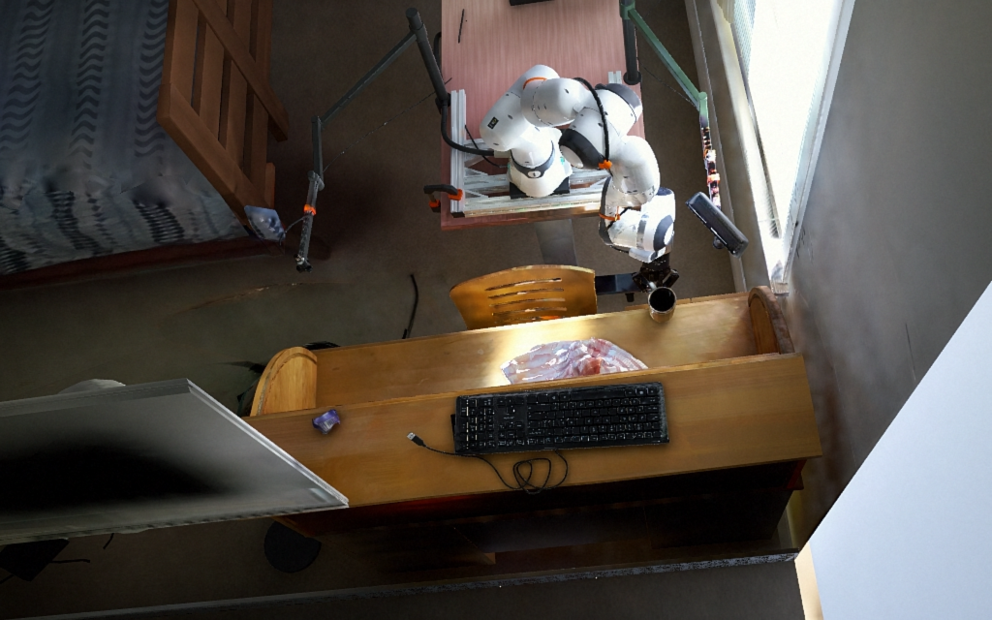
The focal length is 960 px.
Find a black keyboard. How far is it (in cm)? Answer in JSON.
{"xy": [605, 424], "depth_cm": 201.8}
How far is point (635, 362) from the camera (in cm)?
249.8
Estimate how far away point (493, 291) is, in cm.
269.8
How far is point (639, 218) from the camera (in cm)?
244.9
